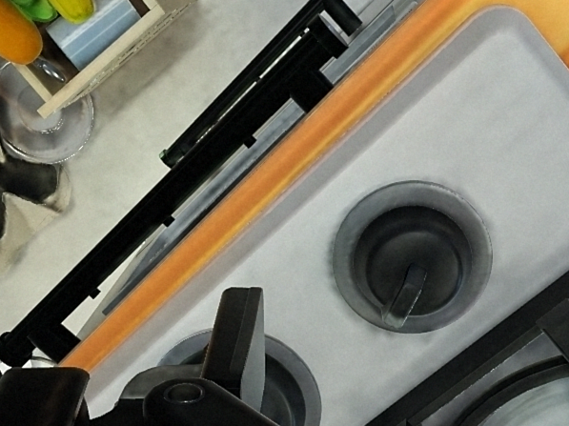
Does the end effector need a leftward or rightward shift to align with the point at <263, 106>? left
Does the end effector need a leftward or rightward shift to align with the point at <308, 178>? left
Would moving the gripper 20 cm in its pointing direction leave it still before the stove knob located at <404, 240>? Reply YES or NO. NO
